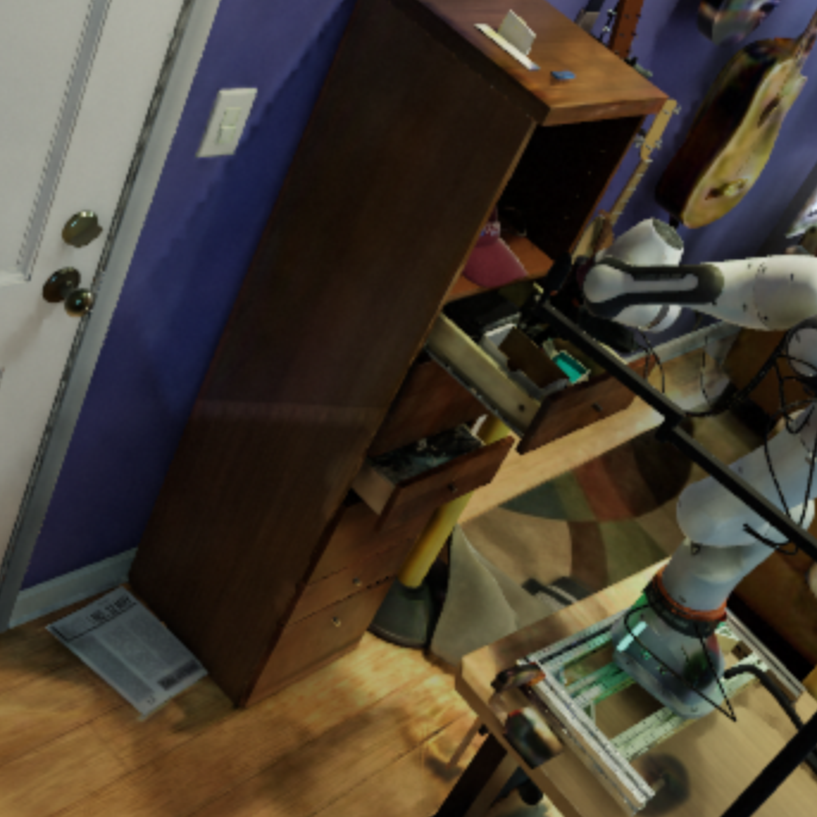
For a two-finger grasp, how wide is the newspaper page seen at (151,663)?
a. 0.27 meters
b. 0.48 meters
a.
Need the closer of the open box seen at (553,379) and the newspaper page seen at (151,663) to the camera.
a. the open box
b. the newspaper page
a.
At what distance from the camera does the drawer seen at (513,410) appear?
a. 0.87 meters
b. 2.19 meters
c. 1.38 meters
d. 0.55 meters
b.
